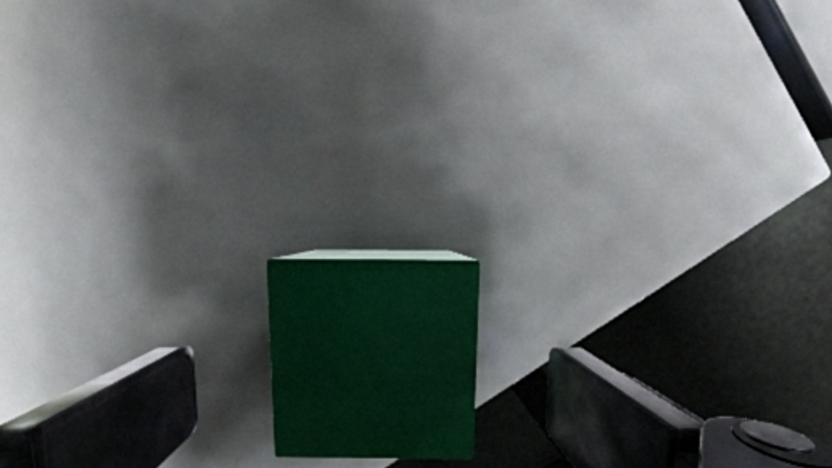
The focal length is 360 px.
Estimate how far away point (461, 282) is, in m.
0.08
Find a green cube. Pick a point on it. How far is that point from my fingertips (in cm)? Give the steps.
Where the fingertips would meet: at (373, 370), depth ≈ 10.0 cm
Green cube: at (385, 372), depth ≈ 8.5 cm
Forward = object depth - fingertip depth = 8.5 - 10.0 = -1.5 cm
Right of the fingertips ≈ 0.3 cm
Down from the fingertips ≈ -0.2 cm
Distance = √(forward² + right² + down²) = √((-1.5)² + 0.3² + (-0.2)²) = 1.5 cm
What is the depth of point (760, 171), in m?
0.13
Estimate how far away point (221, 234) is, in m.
0.13
